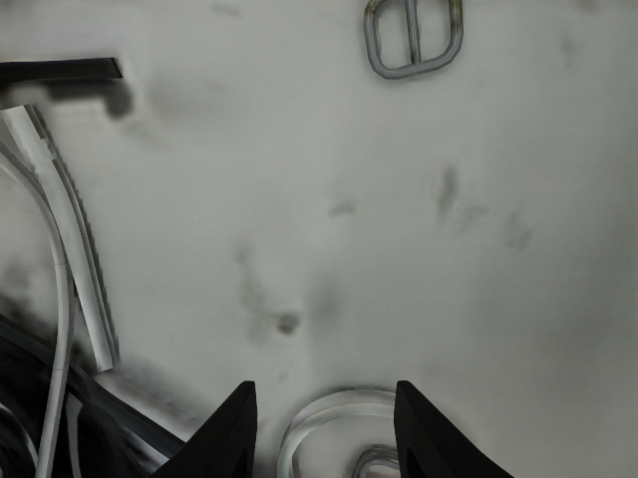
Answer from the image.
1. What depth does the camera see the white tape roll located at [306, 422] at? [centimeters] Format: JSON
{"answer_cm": 14.0}
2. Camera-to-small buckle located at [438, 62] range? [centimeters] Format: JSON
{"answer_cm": 9.1}
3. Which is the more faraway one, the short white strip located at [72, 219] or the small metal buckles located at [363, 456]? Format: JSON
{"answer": "small metal buckles"}
